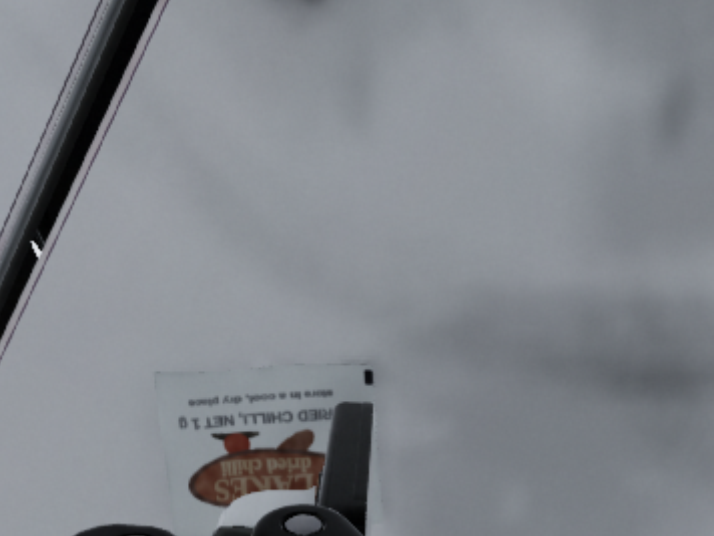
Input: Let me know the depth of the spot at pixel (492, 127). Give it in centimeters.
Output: It's about 25.8 cm away.
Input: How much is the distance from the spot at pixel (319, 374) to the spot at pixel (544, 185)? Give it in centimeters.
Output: Close to 7.8 cm.
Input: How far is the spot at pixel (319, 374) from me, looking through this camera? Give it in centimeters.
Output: About 27.3 cm.
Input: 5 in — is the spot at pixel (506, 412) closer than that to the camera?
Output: no
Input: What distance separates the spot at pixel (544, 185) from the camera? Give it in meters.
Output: 0.261 m from the camera.
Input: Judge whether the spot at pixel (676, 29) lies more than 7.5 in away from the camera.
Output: yes
